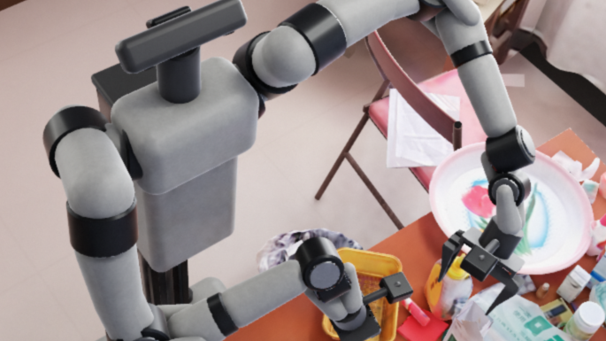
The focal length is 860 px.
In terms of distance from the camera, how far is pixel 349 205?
2.746m

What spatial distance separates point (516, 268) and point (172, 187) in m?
0.541

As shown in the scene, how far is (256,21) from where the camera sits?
10.450 feet

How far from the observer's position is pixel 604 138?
3.005 m

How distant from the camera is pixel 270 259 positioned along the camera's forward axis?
7.652 ft

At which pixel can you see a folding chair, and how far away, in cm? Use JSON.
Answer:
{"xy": [398, 78], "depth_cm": 207.7}

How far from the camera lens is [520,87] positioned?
10.212ft

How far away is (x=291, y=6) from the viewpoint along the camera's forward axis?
3.248m

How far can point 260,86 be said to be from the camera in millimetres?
1266

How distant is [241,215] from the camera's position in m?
2.688

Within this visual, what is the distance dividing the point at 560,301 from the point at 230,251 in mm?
1173

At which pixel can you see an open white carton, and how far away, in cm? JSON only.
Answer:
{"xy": [466, 340], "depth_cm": 148.1}

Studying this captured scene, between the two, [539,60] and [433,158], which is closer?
[433,158]

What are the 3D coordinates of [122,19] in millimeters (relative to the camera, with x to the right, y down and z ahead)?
(-653, -548, 3131)

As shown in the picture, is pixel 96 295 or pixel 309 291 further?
pixel 309 291

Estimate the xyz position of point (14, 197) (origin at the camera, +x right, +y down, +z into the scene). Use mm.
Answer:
(-880, 81, 2657)

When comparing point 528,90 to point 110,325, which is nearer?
point 110,325

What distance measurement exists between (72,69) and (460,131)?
1550mm

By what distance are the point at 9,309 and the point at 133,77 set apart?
4.313 feet
